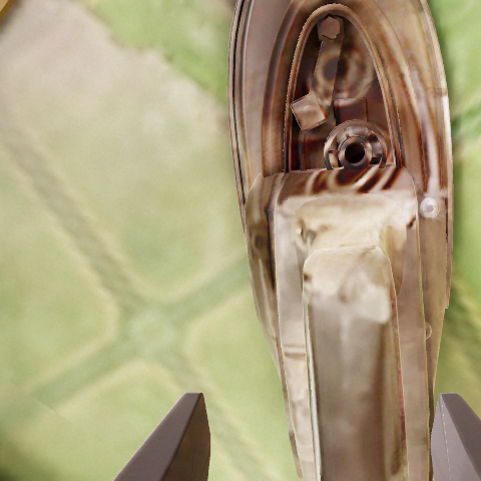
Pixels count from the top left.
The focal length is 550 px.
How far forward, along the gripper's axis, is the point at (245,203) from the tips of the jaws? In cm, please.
17.0 cm
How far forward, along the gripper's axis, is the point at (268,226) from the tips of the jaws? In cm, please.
14.2 cm
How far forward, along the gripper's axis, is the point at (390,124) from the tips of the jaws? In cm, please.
16.6 cm
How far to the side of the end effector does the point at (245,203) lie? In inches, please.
Left 1.4 in
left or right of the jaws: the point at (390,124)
Right
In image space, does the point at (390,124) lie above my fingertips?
Yes
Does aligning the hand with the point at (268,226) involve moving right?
No
